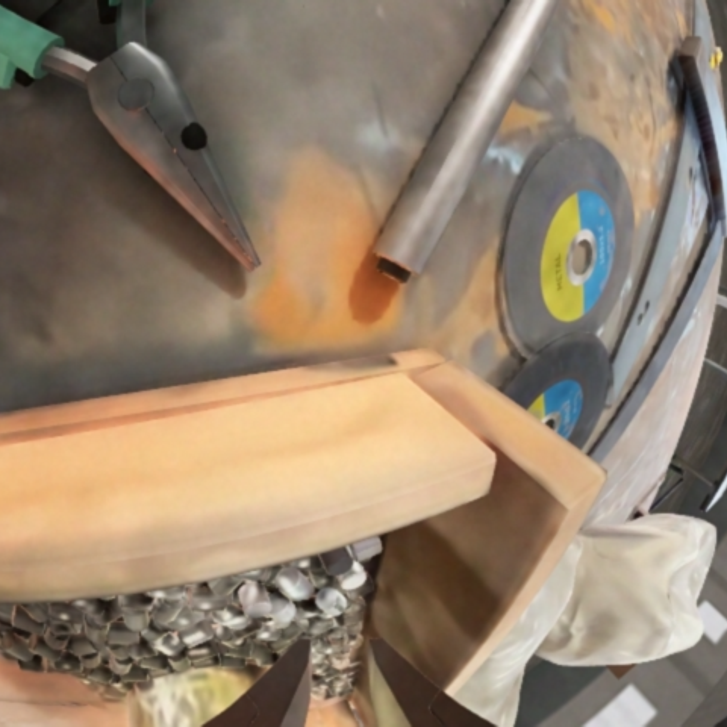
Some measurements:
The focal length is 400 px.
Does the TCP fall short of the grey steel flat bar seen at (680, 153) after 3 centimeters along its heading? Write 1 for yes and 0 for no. 1
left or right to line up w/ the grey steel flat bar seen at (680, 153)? Right.
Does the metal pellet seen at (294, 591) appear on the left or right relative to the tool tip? Left.
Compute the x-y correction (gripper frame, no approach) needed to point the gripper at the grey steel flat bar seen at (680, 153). 19.6 centimeters right; 19.9 centimeters up.
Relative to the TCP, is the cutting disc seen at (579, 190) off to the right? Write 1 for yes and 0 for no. 1
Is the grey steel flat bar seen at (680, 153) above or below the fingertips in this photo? Above.
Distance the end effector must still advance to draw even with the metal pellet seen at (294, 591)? Around 1.4 centimeters.
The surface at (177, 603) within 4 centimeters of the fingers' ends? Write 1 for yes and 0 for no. 0
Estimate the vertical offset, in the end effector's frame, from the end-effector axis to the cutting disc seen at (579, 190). 15.0 centimeters up.
